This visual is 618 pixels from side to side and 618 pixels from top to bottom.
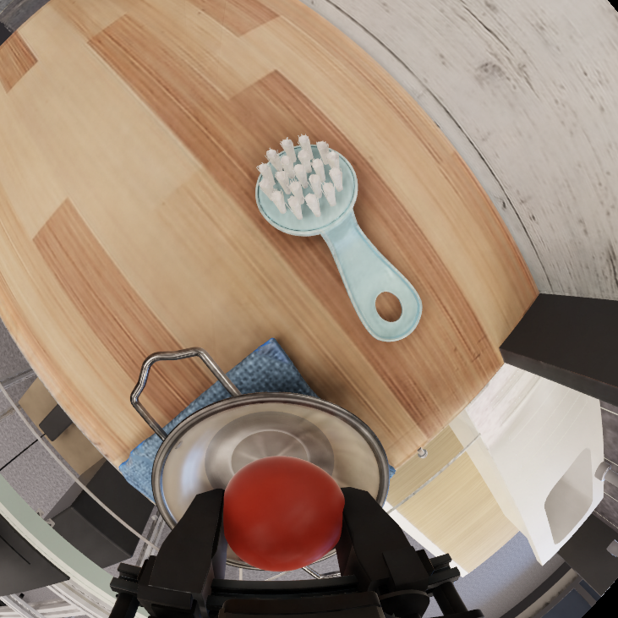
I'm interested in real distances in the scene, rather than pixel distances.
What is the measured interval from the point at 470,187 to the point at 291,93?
0.341ft

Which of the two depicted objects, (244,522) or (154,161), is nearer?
(244,522)

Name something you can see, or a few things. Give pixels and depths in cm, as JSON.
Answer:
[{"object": "light blue brush", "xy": [313, 177], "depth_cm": 10.2}]

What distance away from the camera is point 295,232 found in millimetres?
114

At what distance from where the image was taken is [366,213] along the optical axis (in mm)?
135

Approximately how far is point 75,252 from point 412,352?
0.559ft

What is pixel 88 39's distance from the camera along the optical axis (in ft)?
0.321

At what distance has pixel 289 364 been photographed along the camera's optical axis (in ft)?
0.429

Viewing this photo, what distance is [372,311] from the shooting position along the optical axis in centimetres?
13.8

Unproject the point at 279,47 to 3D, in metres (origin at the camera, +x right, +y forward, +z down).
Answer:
(-0.010, 0.119, -0.134)

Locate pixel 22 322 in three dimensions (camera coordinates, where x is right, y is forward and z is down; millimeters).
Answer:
(-149, 113, 9)

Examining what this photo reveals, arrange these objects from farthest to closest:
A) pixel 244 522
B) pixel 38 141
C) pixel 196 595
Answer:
1. pixel 38 141
2. pixel 244 522
3. pixel 196 595

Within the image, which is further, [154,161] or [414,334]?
[414,334]

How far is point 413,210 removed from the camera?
0.139 meters

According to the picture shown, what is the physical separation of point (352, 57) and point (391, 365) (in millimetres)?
161

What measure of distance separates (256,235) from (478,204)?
0.119 metres

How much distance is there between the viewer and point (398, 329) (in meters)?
0.138

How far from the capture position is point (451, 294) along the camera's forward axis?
14.7 cm
